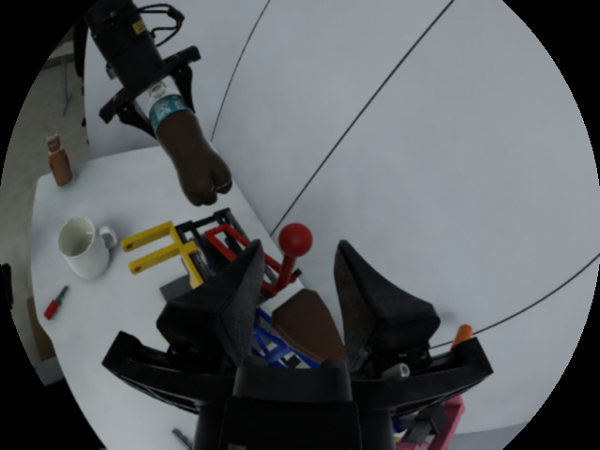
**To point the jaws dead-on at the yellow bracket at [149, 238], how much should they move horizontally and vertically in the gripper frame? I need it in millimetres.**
Left 171mm, down 33mm.

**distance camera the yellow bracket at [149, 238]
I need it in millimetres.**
193mm.

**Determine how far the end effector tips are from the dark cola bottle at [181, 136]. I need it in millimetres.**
200mm.

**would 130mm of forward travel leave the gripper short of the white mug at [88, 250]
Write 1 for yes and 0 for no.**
0

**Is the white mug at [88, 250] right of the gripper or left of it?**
Left.

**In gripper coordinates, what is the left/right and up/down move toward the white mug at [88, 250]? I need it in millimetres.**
Left 345mm, down 66mm.

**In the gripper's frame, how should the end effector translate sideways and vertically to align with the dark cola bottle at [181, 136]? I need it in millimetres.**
Left 141mm, up 67mm.

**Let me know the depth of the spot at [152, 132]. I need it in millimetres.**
211mm.

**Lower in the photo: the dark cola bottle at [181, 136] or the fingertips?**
The fingertips.

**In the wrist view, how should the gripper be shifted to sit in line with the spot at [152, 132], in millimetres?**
Left 201mm, up 80mm.

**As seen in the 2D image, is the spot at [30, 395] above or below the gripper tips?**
Below.

